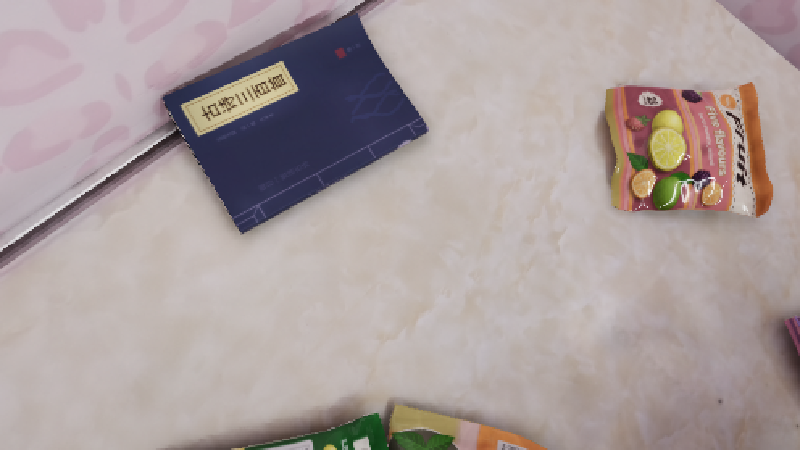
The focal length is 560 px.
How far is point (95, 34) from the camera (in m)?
0.356
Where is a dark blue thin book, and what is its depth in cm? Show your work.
Location: (262, 112)
Endpoints: (200, 167), (385, 65)
Apparent size = sqrt((385 - 200)**2 + (167 - 65)**2) = 211 px
Actual size ~ 18.3 cm
Distance from the camera = focal length * actual size / apparent size = 560 * 18.3 / 211 = 48.6 cm
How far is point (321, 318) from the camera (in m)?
0.431
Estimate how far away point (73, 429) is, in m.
0.372
